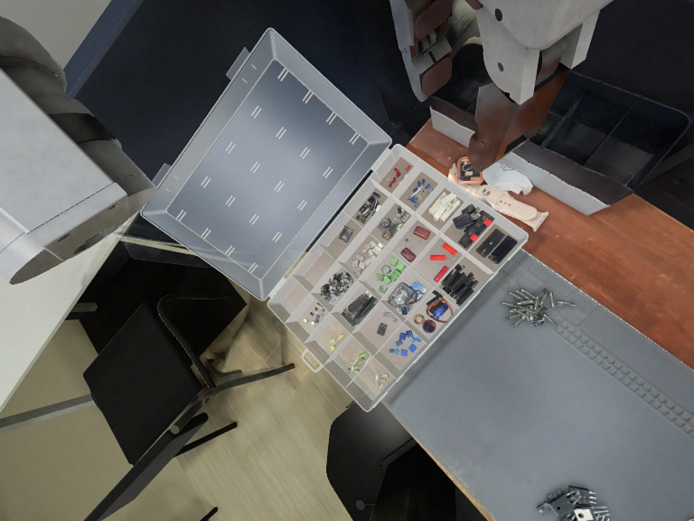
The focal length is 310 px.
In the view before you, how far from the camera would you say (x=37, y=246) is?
5.27 inches

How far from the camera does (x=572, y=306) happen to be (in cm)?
40.7

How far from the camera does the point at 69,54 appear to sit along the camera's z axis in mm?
1442

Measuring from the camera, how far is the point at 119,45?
533 mm

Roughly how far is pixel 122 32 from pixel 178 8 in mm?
106

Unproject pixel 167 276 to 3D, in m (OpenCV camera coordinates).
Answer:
(-0.919, 0.081, 1.583)

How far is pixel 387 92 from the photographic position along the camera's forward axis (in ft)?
3.568

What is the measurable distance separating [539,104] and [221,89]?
731 mm

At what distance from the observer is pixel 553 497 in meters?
0.391

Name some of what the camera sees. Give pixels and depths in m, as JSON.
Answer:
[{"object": "clear plastic organizer box", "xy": [321, 264], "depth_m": 0.522}, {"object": "black chair", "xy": [134, 401], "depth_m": 0.980}, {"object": "black rectangular block", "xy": [492, 243], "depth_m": 0.435}, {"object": "clear hinged organizer lid", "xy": [295, 160], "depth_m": 0.474}, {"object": "white paper", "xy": [494, 177], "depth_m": 0.446}]

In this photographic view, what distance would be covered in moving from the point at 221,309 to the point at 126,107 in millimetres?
1019

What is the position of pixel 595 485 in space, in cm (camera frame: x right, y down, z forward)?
(30.8, 27.8, 38.3)

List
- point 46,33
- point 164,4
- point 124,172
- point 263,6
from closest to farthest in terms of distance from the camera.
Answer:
point 124,172 < point 164,4 < point 263,6 < point 46,33

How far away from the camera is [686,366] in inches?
14.56

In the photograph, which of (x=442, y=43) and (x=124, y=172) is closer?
(x=124, y=172)

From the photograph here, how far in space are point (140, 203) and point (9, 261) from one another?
0.227 ft

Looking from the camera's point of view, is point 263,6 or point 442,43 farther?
point 263,6

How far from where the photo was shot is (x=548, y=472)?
39.9cm
